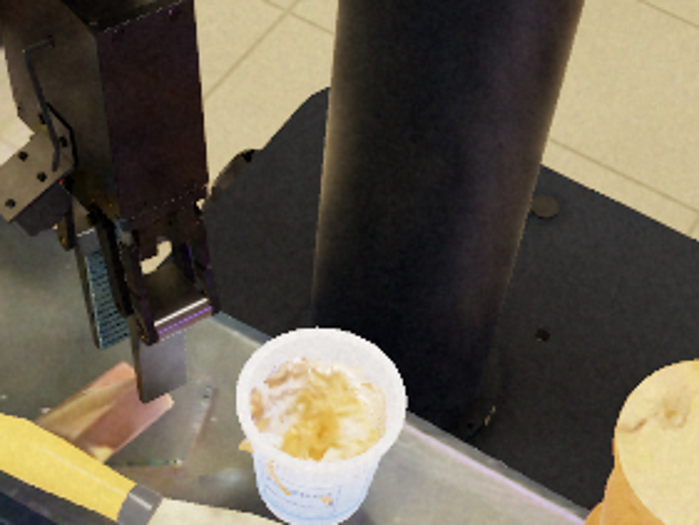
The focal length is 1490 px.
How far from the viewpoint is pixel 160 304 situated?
24.75 inches

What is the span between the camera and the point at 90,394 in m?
0.706

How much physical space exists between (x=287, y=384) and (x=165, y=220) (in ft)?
0.357

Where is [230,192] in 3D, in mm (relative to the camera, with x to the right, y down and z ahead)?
(-114, -66, 1431)

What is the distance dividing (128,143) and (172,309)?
0.095 meters

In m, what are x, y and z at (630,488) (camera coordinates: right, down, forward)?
(0.114, 0.092, 0.604)

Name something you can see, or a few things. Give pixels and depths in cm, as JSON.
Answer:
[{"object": "plastic cup", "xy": [302, 379], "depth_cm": 67.7}]

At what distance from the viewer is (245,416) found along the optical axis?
0.648 meters

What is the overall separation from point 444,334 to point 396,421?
0.496 m

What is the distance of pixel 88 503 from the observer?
0.686 metres

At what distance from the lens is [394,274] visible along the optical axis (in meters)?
1.086

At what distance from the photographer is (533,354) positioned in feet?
4.404

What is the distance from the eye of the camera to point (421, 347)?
115.3 centimetres

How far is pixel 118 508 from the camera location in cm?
68.2
